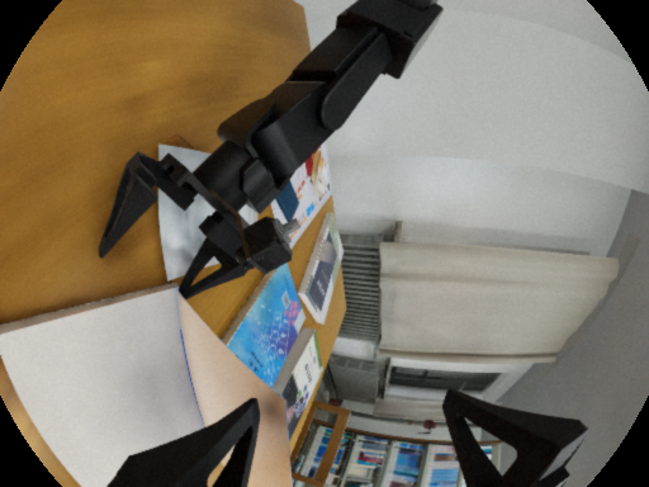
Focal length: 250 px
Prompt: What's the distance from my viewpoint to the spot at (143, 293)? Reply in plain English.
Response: Judging by eye, the spot at (143, 293) is 7.6 inches from the camera.

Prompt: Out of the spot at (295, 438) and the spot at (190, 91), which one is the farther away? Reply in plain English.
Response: Looking at the spot at (295, 438) and the spot at (190, 91), the one further back is the spot at (295, 438).

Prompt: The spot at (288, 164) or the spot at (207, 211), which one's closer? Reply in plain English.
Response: The spot at (207, 211) and the spot at (288, 164) differ in depth, and the closer of them is the spot at (288, 164).

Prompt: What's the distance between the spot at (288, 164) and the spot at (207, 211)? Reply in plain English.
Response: Taking depth into account, the spot at (288, 164) and the spot at (207, 211) are 4.9 inches apart.

